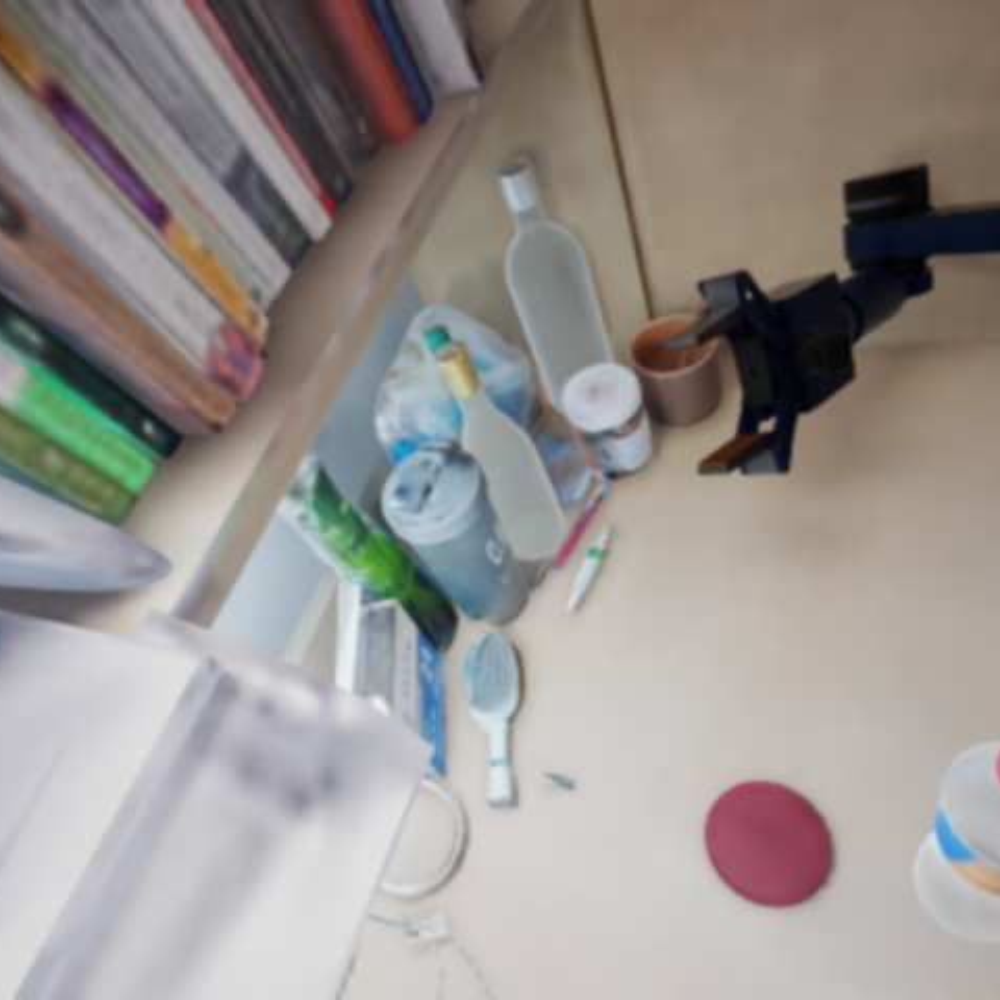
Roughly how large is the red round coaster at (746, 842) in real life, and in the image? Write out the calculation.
True size ≈ 9.2 cm
Edge pixels: (727, 885), (810, 802)
Apparent size = √((810 - 727)² + (885 - 802)²) = 117 px
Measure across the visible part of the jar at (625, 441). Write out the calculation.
True size ≈ 8.2 cm
Edge pixels: (579, 455), (651, 434)
Apparent size = √((651 - 579)² + (455 - 434)²) = 75 px
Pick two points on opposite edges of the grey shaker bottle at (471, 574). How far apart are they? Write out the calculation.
True size ≈ 7.3 cm
Edge pixels: (447, 589), (512, 552)
Apparent size = √((512 - 447)² + (589 - 552)²) = 75 px
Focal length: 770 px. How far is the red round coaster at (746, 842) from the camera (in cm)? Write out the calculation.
Distance = focal length · true size / apparent size = 770 · 9.2 / 117 = 60.5 cm
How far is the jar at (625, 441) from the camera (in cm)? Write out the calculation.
Distance = focal length · true size / apparent size = 770 · 8.2 / 75 = 84.2 cm
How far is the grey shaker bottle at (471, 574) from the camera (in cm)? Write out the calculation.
Distance = focal length · true size / apparent size = 770 · 7.3 / 75 = 74.9 cm
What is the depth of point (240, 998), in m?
0.24
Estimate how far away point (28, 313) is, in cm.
30.8
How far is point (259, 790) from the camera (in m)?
0.27
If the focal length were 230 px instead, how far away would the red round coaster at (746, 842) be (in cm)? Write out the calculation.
Distance = focal length · true size / apparent size = 230 · 9.2 / 117 = 18.1 cm
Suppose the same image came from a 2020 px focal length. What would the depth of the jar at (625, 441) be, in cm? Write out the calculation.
Distance = focal length · true size / apparent size = 2020 · 8.2 / 75 = 220.9 cm
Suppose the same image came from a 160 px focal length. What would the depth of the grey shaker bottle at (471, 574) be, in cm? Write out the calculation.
Distance = focal length · true size / apparent size = 160 · 7.3 / 75 = 15.6 cm
